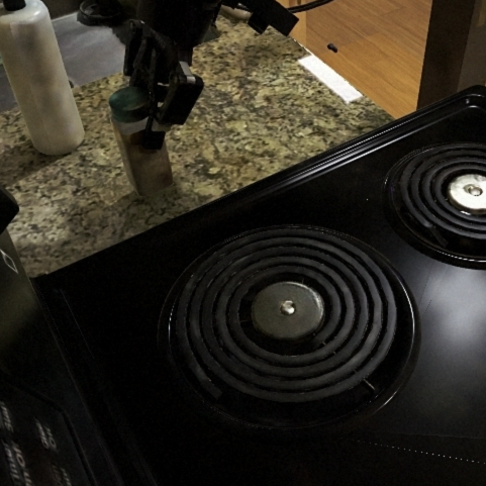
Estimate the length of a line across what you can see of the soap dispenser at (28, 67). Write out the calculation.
True span ≈ 6.7 cm
Edge pixels: (7, 75), (61, 56)
Span in the image = sqrt((61 - 7)^2 + (75 - 56)^2) = 57 px
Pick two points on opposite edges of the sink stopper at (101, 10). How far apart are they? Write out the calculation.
True span ≈ 8.9 cm
Edge pixels: (80, 10), (122, 10)
Span in the image = 122 - 80 = 42 px
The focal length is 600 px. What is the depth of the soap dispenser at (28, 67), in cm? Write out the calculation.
Distance = focal length * true span / span in the image = 600 * 6.7 / 57 = 70.5 cm
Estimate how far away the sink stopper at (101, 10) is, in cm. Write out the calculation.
Distance = focal length * true span / span in the image = 600 * 8.9 / 42 = 127.1 cm
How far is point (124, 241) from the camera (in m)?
0.58
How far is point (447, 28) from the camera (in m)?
1.05
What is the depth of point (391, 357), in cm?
50.3
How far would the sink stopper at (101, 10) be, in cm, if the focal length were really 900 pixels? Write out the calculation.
Distance = focal length * true span / span in the image = 900 * 8.9 / 42 = 190.7 cm
